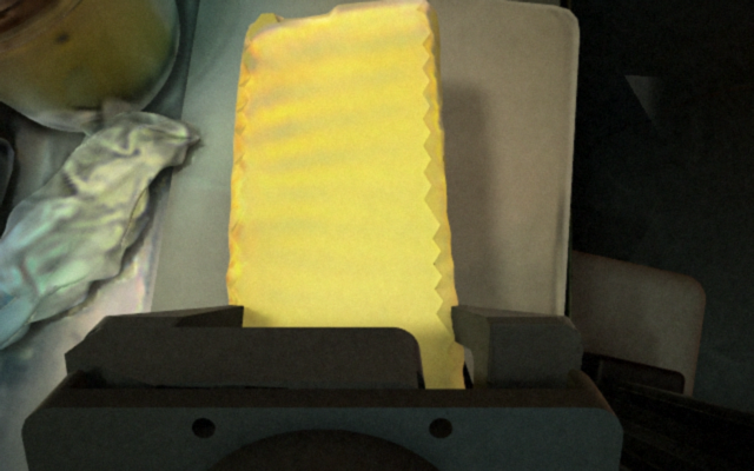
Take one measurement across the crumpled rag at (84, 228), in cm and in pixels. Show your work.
Actual span ≈ 5.3 cm
Edges: (29, 195), (124, 253)
Apparent span = √((124 − 29)² + (253 − 195)²) = 111 px
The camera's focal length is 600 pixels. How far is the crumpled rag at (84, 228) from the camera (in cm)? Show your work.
Depth = focal length × actual span / apparent span = 600 × 5.3 / 111 = 28.6 cm
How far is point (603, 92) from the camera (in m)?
1.176
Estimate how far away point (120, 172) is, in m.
0.276
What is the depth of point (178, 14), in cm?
31.7
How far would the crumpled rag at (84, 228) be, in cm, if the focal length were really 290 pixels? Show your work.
Depth = focal length × actual span / apparent span = 290 × 5.3 / 111 = 13.8 cm
